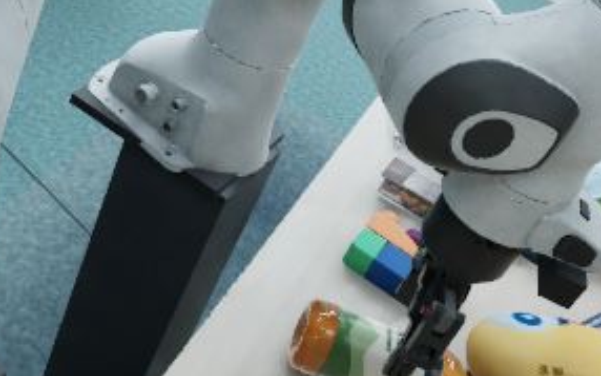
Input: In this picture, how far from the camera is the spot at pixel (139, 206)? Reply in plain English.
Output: The estimated depth of the spot at pixel (139, 206) from the camera is 1.05 m.
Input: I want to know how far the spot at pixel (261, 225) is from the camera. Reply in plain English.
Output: Along the camera's viewing axis, the spot at pixel (261, 225) is 2.13 m out.
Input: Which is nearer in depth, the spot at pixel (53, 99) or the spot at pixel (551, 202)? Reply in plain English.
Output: Between the spot at pixel (551, 202) and the spot at pixel (53, 99), the nearer to the camera turns out to be the spot at pixel (551, 202).
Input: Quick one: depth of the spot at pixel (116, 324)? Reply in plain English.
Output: The image puts the spot at pixel (116, 324) at a depth of 1.16 m.
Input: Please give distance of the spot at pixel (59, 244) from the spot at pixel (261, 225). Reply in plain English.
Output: The spot at pixel (261, 225) lies at a distance from the spot at pixel (59, 244) of about 0.50 m.
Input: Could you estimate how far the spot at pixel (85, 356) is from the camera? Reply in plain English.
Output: The image puts the spot at pixel (85, 356) at a depth of 1.22 m.
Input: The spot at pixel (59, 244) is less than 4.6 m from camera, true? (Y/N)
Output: Y
